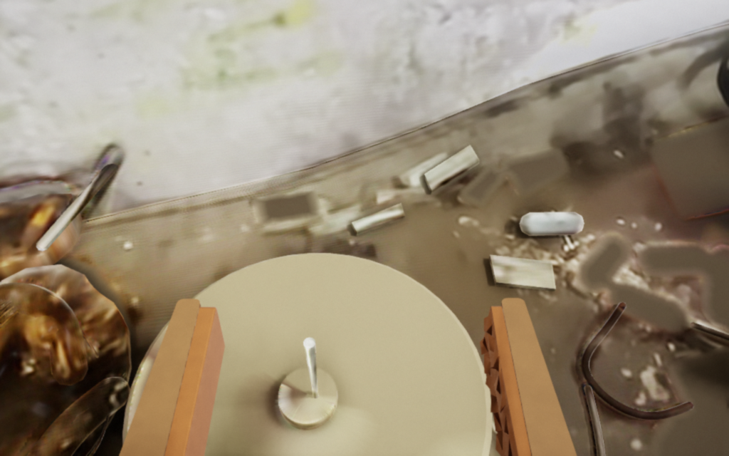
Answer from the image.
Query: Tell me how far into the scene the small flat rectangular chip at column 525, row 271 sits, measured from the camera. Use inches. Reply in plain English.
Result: In camera coordinates, the small flat rectangular chip at column 525, row 271 has a depth of 11.2 inches.
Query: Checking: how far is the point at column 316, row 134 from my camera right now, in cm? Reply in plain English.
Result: The point at column 316, row 134 lies at roughly 32.0 centimeters from the camera.
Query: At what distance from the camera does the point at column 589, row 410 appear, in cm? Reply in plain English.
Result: From the lens, the point at column 589, row 410 is about 25.0 centimeters away.
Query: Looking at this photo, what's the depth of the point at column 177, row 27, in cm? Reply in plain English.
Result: The camera is separated from the point at column 177, row 27 by 25.8 centimeters.
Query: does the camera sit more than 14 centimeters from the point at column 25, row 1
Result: Yes
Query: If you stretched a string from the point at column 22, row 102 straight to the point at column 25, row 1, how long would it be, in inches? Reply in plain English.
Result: In the real scene, the point at column 22, row 102 and the point at column 25, row 1 are separated by 1.8 inches, point to point.
